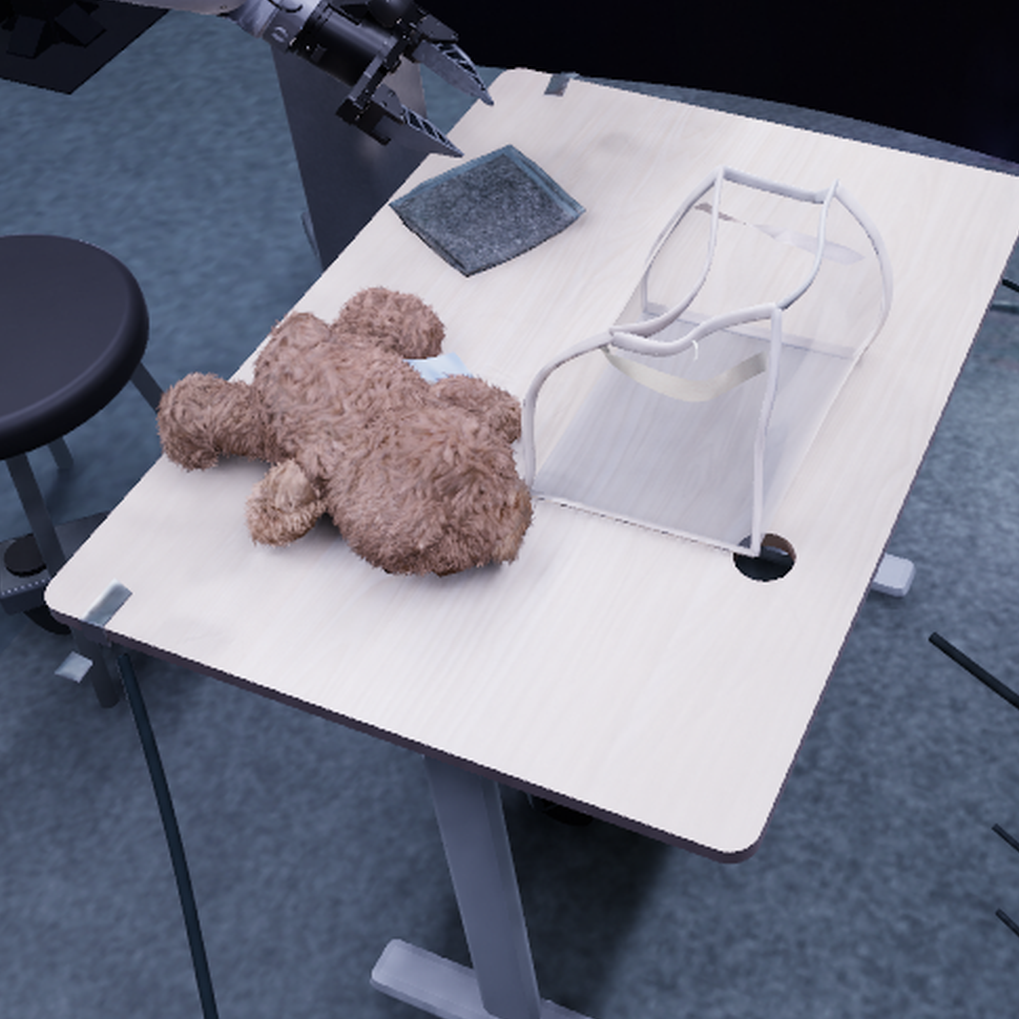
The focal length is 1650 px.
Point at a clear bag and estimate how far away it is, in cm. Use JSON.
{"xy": [715, 383], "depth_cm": 126.1}
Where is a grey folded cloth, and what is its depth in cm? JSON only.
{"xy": [473, 236], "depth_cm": 160.0}
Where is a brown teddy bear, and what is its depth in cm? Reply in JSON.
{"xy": [402, 505], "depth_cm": 121.1}
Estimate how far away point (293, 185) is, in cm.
269.0
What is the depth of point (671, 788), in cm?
114.7
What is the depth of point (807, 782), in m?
1.839
